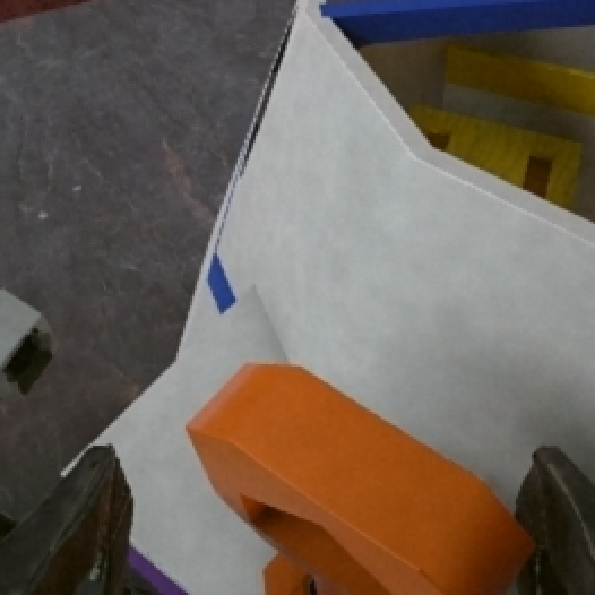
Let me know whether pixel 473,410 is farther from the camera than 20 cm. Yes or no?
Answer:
No
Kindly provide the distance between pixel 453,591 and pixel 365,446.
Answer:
1.8 cm
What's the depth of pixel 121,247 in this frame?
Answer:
41.2 cm
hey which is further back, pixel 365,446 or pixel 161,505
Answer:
Pixel 161,505
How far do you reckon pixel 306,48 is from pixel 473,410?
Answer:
7.8 cm
